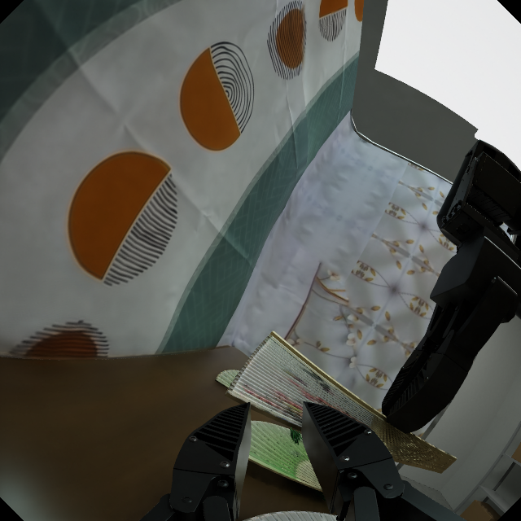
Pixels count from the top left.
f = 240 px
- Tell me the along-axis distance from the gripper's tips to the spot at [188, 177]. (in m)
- 0.142 m
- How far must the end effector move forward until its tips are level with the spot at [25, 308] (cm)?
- 1.8 cm
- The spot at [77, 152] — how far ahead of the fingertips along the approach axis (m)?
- 0.009 m
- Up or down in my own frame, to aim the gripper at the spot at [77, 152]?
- up
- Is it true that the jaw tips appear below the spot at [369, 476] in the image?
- no
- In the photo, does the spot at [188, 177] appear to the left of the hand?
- yes
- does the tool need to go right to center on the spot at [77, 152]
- no
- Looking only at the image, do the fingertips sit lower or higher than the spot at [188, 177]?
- lower
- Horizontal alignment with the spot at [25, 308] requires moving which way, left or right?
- left
